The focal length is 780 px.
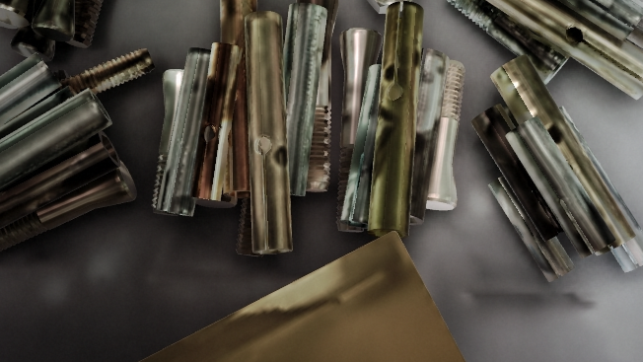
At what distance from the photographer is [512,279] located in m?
0.20

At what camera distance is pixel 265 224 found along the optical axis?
190 mm

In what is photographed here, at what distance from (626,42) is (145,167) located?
12.9 cm

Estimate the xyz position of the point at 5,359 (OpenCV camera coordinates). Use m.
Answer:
(-0.081, 0.046, 0.201)

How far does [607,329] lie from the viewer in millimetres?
200

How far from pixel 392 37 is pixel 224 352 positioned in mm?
88

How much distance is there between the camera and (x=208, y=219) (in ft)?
0.68

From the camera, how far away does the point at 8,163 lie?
18.3 cm

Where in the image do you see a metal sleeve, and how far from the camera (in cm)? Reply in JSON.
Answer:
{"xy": [542, 167], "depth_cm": 18.4}

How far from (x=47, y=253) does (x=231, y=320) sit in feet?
0.26

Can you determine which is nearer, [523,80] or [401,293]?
[401,293]

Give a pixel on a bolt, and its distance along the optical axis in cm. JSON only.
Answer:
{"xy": [43, 24], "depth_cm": 19.8}

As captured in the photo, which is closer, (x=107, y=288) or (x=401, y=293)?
(x=401, y=293)

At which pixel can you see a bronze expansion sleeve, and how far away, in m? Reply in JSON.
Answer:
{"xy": [275, 209], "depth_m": 0.183}

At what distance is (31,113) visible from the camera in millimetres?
193

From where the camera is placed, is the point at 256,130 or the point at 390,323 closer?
the point at 390,323

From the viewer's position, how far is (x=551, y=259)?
0.20m

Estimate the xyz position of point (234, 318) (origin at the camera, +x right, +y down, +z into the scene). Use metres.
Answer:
(-0.017, 0.026, 0.148)

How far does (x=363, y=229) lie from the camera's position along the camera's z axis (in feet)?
0.66

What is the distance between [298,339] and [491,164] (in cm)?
8.6
